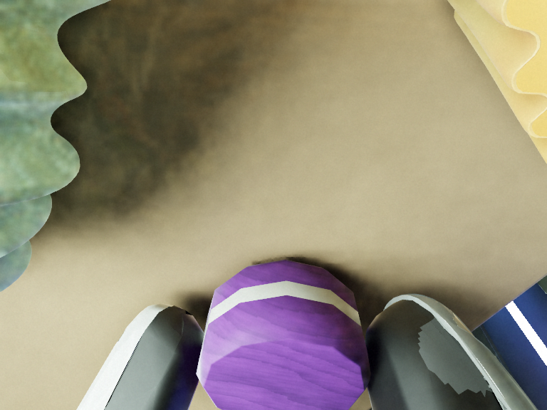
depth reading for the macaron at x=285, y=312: 7 cm
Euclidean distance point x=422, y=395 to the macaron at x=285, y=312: 3 cm
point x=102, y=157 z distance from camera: 7 cm
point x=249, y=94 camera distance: 6 cm
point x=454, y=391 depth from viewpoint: 6 cm
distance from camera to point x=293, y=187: 7 cm
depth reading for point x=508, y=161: 7 cm
